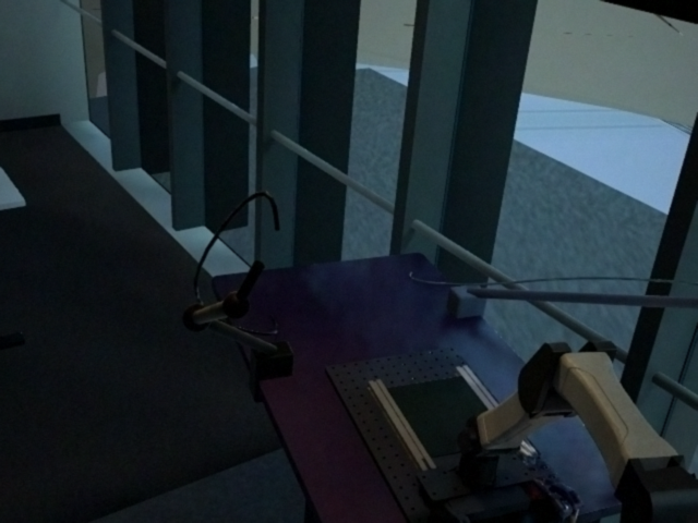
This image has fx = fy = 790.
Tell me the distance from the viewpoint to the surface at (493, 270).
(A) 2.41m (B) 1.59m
A

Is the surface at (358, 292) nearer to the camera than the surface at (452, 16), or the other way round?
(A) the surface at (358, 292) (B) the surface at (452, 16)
A

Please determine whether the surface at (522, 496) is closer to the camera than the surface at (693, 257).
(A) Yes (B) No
A

